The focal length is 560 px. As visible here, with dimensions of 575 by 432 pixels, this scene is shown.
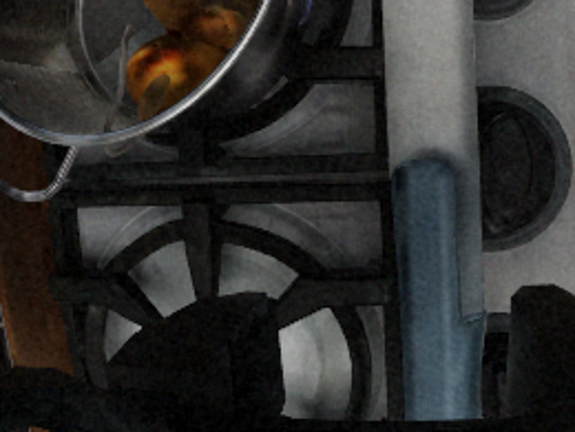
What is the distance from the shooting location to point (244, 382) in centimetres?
8.4

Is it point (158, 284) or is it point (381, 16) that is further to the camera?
point (158, 284)

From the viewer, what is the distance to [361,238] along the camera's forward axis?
0.653ft

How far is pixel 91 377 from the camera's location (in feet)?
0.696

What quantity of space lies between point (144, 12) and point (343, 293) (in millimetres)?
116

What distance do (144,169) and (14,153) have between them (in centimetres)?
8.3

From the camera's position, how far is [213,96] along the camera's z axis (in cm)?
13.0

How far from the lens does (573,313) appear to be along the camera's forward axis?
0.288 ft

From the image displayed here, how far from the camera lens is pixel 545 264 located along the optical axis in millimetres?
189

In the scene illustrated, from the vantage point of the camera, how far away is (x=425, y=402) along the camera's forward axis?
0.182 metres

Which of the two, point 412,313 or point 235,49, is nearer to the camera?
point 235,49

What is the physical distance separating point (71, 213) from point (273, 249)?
0.086m

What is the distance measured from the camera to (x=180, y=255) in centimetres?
21.7

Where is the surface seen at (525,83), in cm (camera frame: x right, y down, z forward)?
(8.3, -4.7, 18.0)

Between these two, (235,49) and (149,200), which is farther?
(149,200)

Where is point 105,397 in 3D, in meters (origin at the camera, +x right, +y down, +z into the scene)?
(-0.011, 0.011, 0.031)

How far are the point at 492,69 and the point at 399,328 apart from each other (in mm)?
97
